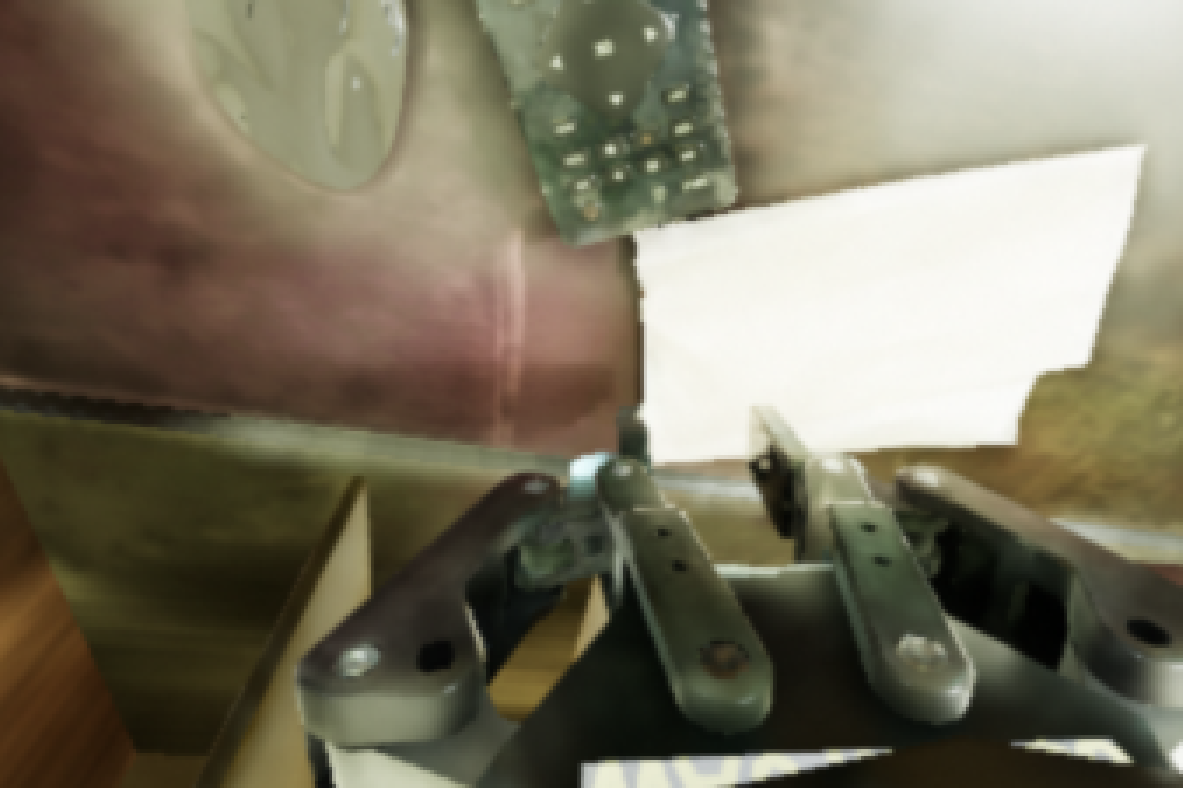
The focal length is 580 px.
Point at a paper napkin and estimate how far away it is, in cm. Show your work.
Position in the image: (1013, 281)
Opposite edges: (644, 355), (1109, 289)
Size in the image = sqrt((1109 - 644)^2 + (355 - 289)^2) = 470 px
Actual size: about 17.5 cm
Depth = focal length * actual size / size in the image = 580 * 17.5 / 470 = 21.6 cm
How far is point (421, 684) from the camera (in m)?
0.073
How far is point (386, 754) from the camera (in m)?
0.073
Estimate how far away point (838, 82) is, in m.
0.176
